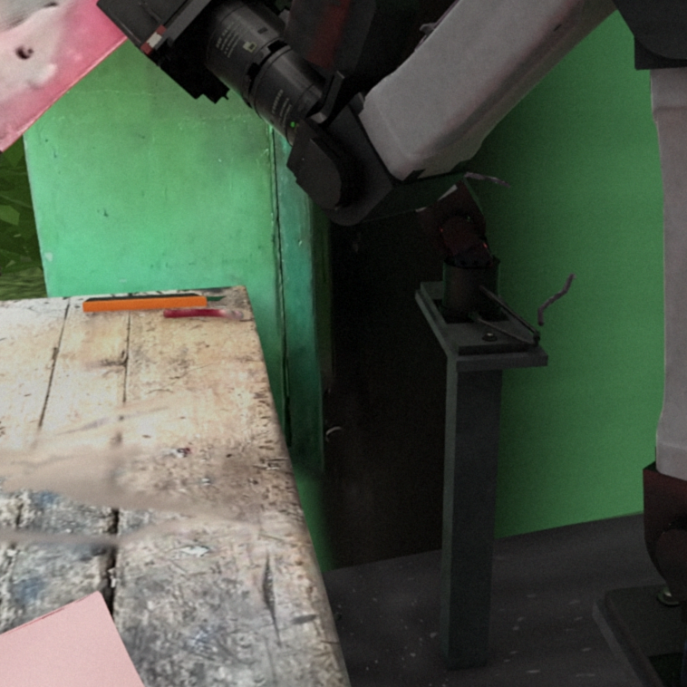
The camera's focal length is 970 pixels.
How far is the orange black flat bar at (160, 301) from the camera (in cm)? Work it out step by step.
Actual span ≈ 15.4 cm
Endpoints: (82, 305), (223, 298)
Apparent span = sqrt((223 - 82)^2 + (305 - 298)^2) = 141 px
Distance from the camera = focal length * actual span / apparent span = 970 * 15.4 / 141 = 105.9 cm
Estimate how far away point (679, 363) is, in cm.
46.7
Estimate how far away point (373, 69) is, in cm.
58.3
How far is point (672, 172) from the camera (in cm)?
44.1
